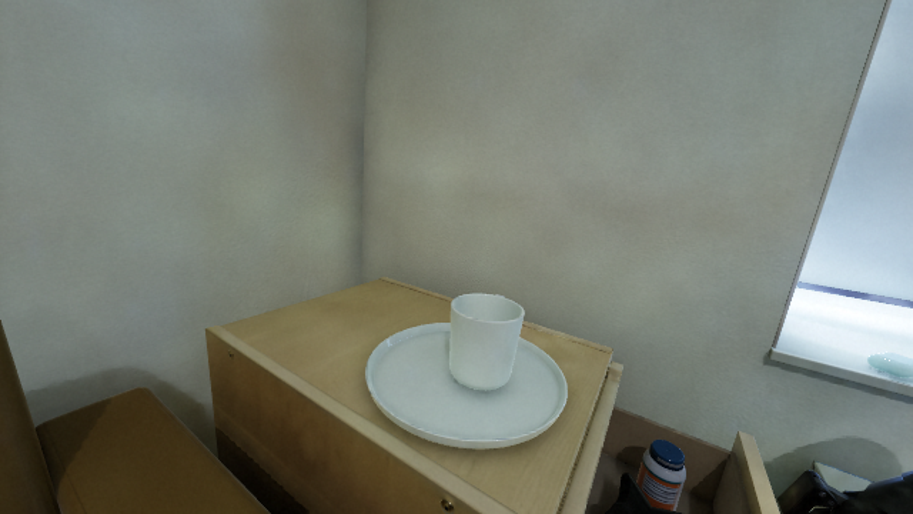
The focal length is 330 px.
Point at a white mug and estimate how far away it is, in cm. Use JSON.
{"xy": [480, 337], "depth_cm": 38.4}
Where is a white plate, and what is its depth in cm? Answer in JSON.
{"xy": [424, 399], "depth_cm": 39.4}
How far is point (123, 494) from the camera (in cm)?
30.8
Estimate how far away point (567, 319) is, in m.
0.715
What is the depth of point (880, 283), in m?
0.713
